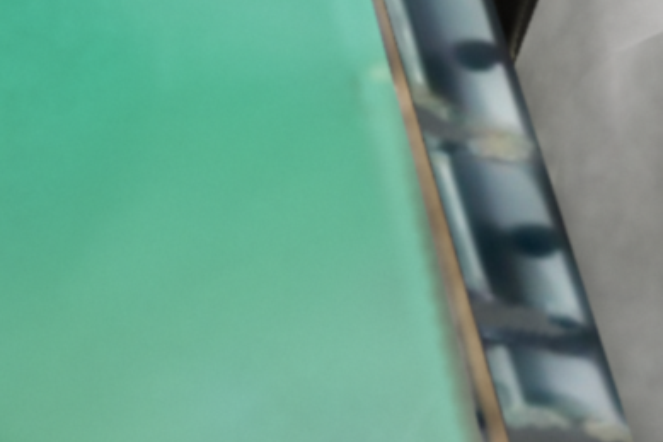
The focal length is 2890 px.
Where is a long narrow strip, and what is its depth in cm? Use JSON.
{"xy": [524, 338], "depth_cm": 46.1}
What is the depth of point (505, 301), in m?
0.463
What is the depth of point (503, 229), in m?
0.470
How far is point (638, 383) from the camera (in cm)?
58.8
